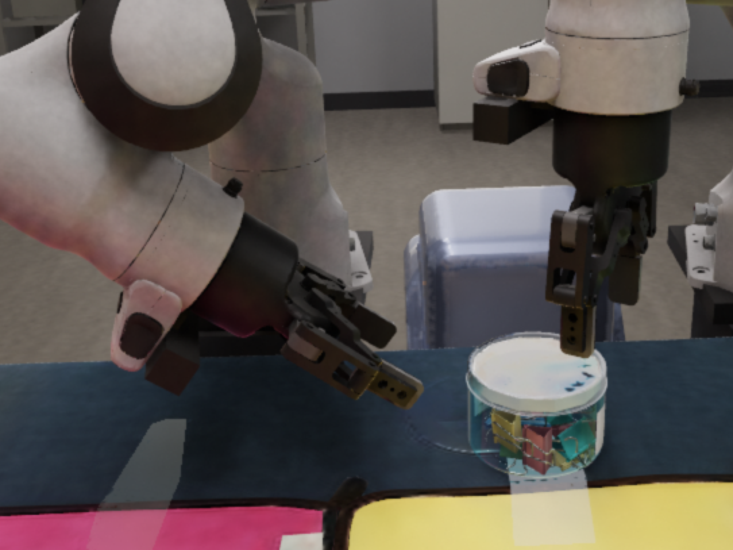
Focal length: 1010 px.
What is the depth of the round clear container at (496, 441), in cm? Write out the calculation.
Actual span ≈ 9.8 cm
Edge pixels: (468, 430), (603, 437)
Span in pixels = √((603 - 468)² + (437 - 430)²) = 135 px
Depth = focal length · actual span / span in pixels = 1010 · 9.8 / 135 = 73.3 cm
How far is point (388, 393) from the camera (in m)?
0.67
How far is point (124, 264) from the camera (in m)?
0.62
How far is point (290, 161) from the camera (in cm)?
91.4
